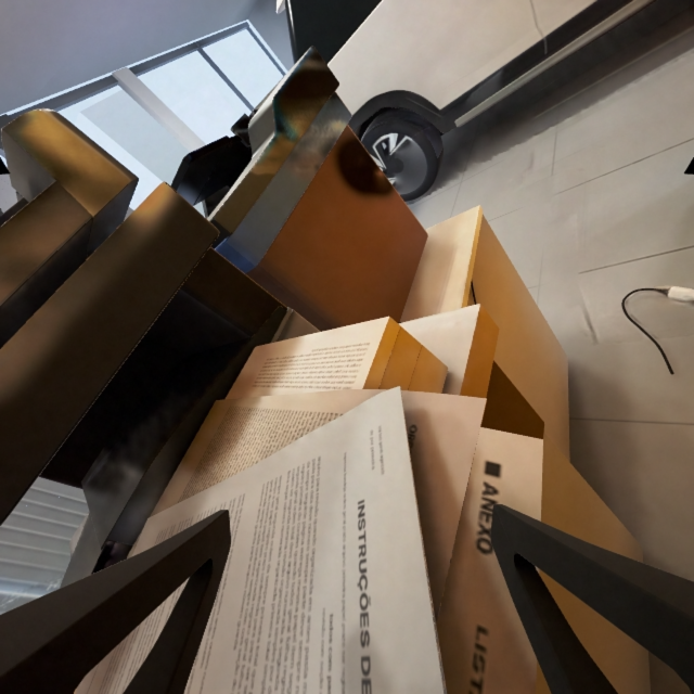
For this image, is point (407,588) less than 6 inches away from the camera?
Yep
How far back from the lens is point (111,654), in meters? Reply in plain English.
In camera coordinates, point (111,654) has a depth of 0.222 meters.
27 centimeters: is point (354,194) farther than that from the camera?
Yep
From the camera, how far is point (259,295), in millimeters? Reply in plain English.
Point (259,295) appears at a camera distance of 426 millimeters.
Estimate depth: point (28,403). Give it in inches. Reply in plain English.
The depth of point (28,403) is 9.2 inches.
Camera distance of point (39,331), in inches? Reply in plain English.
Looking through the camera, point (39,331) is about 9.4 inches away.
